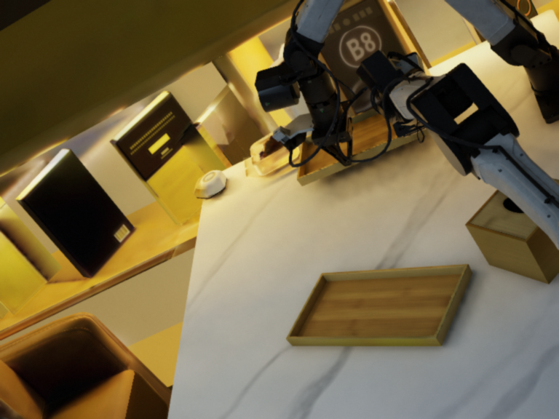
further back: the light wooden tray at (418, 319) or the black book at (65, 191) = The black book
pixel (397, 230) depth (from camera) = 5.4 feet
camera range to pixel (357, 398) = 4.6 feet
the black book at (65, 191) ↔ pixel (474, 328) distance = 4.1 feet
pixel (225, 365) camera range = 5.3 feet
distance to pixel (457, 208) minus distance to pixel (459, 76) = 0.9 feet
distance camera to pixel (165, 201) = 7.6 feet
